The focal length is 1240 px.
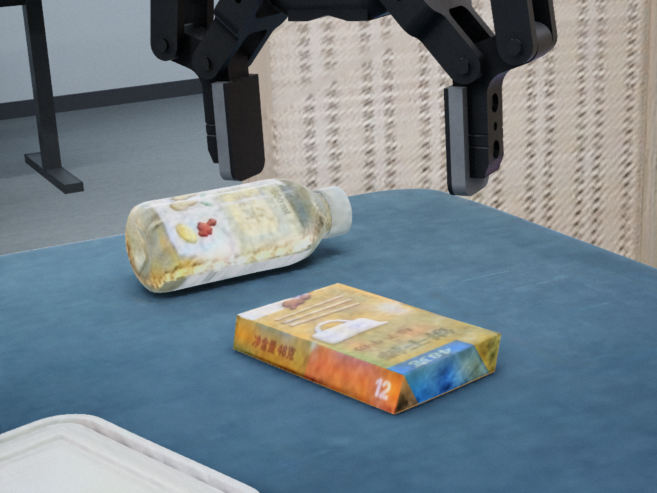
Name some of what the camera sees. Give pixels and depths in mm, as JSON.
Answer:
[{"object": "pale yellow drink bottle", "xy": [160, 241], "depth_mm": 899}]

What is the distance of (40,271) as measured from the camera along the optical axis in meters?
1.00

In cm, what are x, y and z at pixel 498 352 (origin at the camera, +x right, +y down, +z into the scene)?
(10.7, 6.6, 78.1)

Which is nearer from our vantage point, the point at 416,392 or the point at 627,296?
the point at 416,392

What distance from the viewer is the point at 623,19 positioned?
130.5 cm

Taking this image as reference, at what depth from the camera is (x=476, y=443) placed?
2.162ft

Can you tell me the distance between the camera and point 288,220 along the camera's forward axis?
94.4cm

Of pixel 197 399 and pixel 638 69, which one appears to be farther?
pixel 638 69

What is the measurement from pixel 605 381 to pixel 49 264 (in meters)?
0.49

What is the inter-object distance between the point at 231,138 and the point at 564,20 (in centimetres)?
88.4

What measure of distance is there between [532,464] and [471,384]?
0.11 m

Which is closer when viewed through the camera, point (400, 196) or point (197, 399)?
point (197, 399)

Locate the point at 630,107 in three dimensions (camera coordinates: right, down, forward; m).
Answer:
(0.325, -0.150, 1.338)

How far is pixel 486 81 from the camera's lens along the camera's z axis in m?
0.41

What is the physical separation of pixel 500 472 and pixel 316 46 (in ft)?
2.04

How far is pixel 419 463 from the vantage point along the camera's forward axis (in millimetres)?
641

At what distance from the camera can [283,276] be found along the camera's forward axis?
0.95 metres

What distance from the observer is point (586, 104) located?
131.2cm
